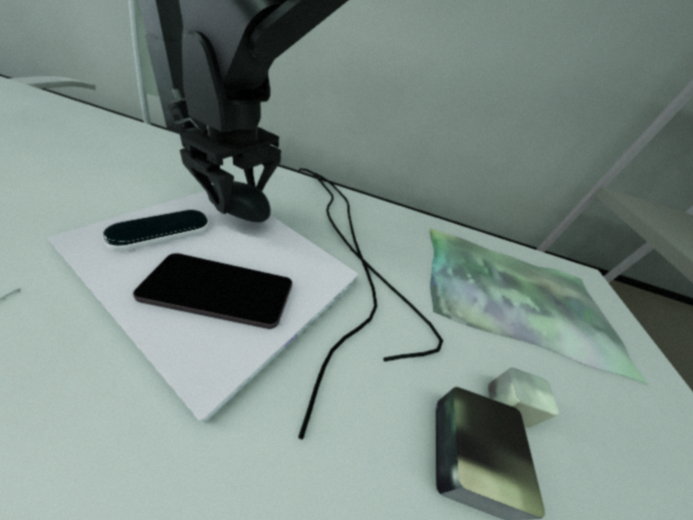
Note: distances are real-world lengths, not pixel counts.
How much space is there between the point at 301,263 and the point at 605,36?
6.356 ft

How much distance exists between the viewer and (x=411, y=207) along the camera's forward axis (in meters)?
2.05

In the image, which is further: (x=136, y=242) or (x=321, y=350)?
(x=136, y=242)

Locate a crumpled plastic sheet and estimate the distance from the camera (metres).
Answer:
(526,316), 0.405 metres

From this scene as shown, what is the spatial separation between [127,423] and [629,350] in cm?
66.4

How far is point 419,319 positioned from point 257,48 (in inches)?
14.22

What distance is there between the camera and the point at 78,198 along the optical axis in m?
0.41

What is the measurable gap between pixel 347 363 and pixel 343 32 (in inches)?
73.73

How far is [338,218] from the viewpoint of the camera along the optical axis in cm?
51.3

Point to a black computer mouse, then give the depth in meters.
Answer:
(258, 204), 0.365 meters

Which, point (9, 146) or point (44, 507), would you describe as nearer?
point (44, 507)

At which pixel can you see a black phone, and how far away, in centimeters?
(218, 296), 29.7 centimeters

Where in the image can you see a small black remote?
(135, 233)

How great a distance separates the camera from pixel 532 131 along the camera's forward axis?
1538mm

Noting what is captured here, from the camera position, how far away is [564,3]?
1.19 m

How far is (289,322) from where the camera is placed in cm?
30.2

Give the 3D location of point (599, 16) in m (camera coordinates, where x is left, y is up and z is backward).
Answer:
(-1.215, 1.171, -1.190)

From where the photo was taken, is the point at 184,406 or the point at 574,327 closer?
the point at 184,406

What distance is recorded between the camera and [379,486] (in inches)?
9.02

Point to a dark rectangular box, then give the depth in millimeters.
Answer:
(472, 470), 210 millimeters

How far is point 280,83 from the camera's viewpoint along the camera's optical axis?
1.73 m

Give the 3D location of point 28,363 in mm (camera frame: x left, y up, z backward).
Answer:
(290, -94, -240)
